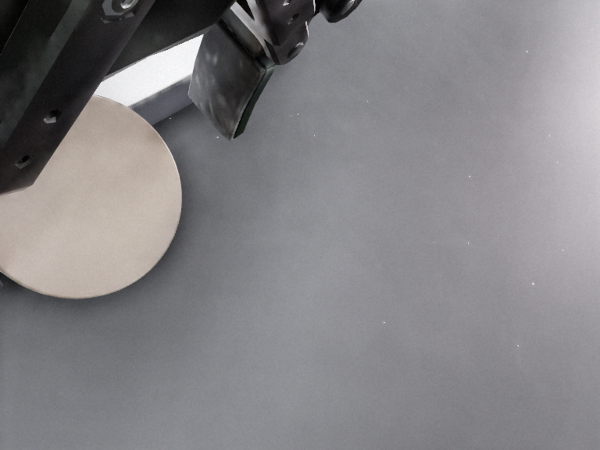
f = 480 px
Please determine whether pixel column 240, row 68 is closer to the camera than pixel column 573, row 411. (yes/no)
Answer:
yes
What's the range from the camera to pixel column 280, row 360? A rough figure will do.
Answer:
~16 cm
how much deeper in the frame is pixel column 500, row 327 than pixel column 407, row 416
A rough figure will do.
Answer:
~3 cm
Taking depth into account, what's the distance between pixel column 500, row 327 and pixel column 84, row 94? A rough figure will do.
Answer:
~19 cm
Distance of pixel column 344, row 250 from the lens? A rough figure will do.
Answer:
~19 cm
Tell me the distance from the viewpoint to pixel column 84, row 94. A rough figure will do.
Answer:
~6 cm
